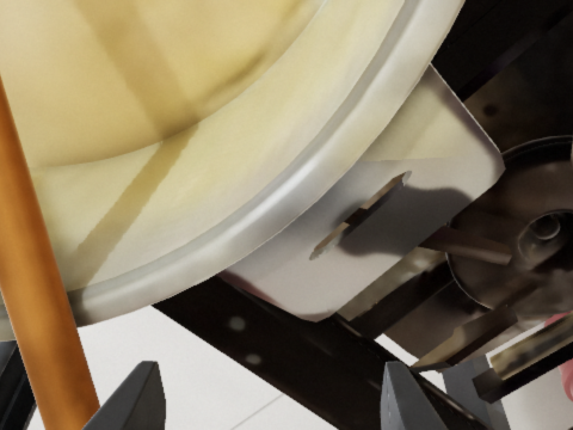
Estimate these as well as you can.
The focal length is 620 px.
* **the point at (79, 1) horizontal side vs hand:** Left.
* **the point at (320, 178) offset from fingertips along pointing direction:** 6 centimetres.
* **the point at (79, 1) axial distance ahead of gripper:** 14 centimetres.
